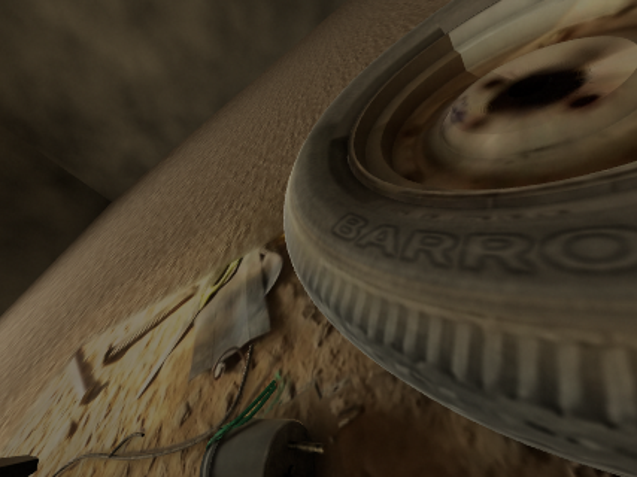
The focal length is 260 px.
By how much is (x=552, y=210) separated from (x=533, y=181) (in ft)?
0.232

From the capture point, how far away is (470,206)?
0.416ft

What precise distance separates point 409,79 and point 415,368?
28.6 cm

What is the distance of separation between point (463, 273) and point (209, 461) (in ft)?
0.720

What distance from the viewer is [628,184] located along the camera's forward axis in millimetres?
95

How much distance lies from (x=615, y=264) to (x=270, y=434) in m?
0.203

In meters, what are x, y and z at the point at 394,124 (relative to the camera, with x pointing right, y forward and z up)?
(0.076, 0.264, 0.114)

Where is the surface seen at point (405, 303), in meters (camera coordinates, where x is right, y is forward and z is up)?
(0.035, 0.107, -0.026)

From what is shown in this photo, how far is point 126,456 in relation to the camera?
317 millimetres

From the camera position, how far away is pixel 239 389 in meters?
0.282

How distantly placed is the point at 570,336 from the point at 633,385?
1.5 cm

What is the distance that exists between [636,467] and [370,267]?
0.094m

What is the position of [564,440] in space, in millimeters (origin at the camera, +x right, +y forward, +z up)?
(75, 82, -61)

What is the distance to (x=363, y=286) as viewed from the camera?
0.407 feet

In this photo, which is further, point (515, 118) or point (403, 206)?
point (515, 118)

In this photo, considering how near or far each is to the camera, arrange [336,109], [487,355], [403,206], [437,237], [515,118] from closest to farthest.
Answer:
[487,355] → [437,237] → [403,206] → [515,118] → [336,109]

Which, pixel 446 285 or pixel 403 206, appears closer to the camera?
pixel 446 285

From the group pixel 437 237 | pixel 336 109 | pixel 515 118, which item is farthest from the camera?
pixel 336 109

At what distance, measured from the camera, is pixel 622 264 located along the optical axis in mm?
71

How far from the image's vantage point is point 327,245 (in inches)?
5.87

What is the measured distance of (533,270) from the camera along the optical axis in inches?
3.23

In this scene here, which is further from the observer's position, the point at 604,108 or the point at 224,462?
the point at 224,462

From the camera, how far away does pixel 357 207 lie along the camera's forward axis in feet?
0.507
